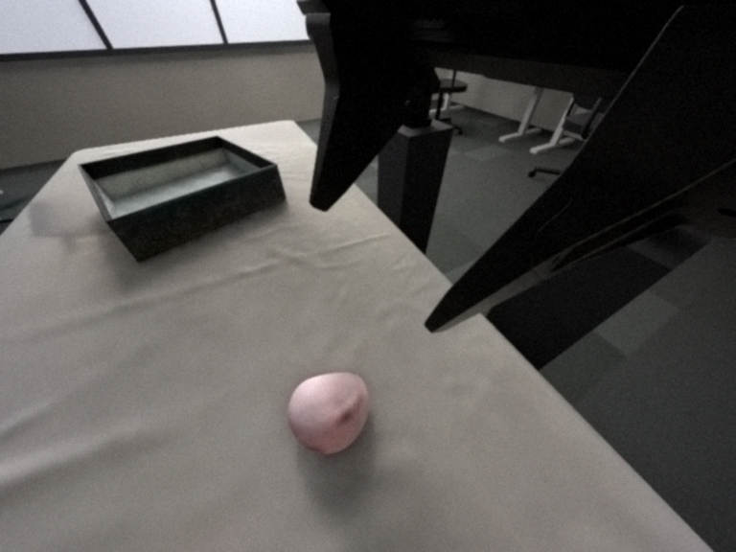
[INFO] the pink egg at (333, 424) depth (cm): 17.4
[INFO] depth at the open box at (133, 201) (cm): 48.3
[INFO] pixel (706, 506) vs pixel (434, 455) nearer camera: pixel (434, 455)
[INFO] sensor-to-pixel (709, 335) distance (cm): 106.8
[INFO] estimated 3D distance, the pink egg at (333, 424) to pixel (434, 455) (cm): 9.8
